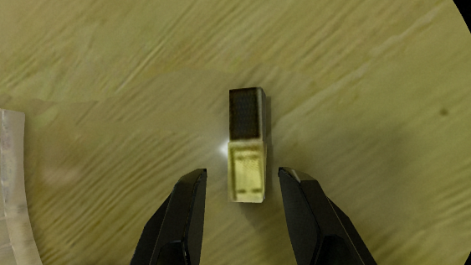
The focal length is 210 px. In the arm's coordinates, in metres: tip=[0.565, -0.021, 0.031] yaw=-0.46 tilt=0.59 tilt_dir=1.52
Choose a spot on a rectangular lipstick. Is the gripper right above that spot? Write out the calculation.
Rectangular lipstick: at (250, 122)
Where the gripper would land: (248, 171)
Gap right in the image ~ 0.000 m
Gap up in the image ~ 0.029 m
Image right, in the arm's axes = (cos(yaw), sin(yaw)) = (cos(-0.46), sin(-0.46)) = (0.896, -0.444)
Image up, in the arm's axes = (-sin(yaw), cos(yaw)) = (0.444, 0.896)
Move = gap right * image right + gap up * image up = 0.000 * (0.896, -0.444) + 0.029 * (0.444, 0.896) = (0.013, 0.026) m
Target = tip + move = (0.565, -0.021) + (0.013, 0.026) = (0.578, 0.005) m
Length of the move = sqrt(0.013**2 + 0.026**2) = 0.029 m
Lined up (within 0.02 m)? 0.029 >= 0.02, so no
